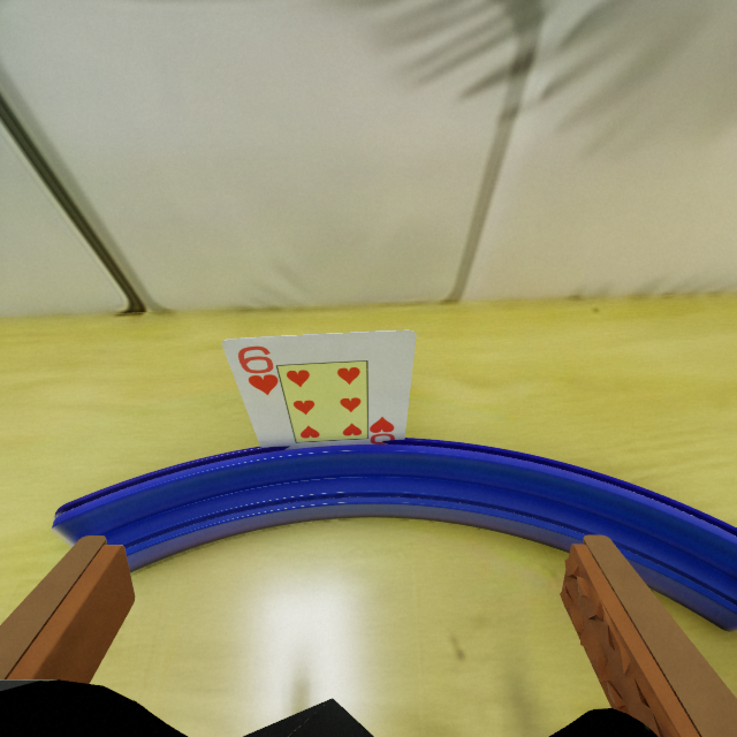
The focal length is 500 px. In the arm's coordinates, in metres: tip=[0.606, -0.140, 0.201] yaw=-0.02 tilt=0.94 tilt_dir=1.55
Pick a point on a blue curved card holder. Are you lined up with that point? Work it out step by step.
Blue curved card holder: pixel (167, 500)
Going straight down, the gripper lands at: (359, 643)
Error right in the picture: about -0.083 m
Error up in the picture: about 0.052 m
Picture right, in the arm's axes = (cos(yaw), sin(yaw)) = (cos(-0.02), sin(-0.02)) = (1.000, -0.020)
Picture up, in the arm's axes = (-sin(yaw), cos(yaw)) = (0.020, 1.000)
Move = error right * picture right + error up * picture up = -0.083 * (1.000, -0.020) + 0.052 * (0.020, 1.000) = (-0.082, 0.054) m
Target = tip + move = (0.606, -0.140) + (-0.082, 0.054) = (0.524, -0.086) m
Distance to move = sqrt((-0.082)^2 + 0.054^2) = 0.098 m
Lined up (within 0.02 m)? 0.098 >= 0.02, so no
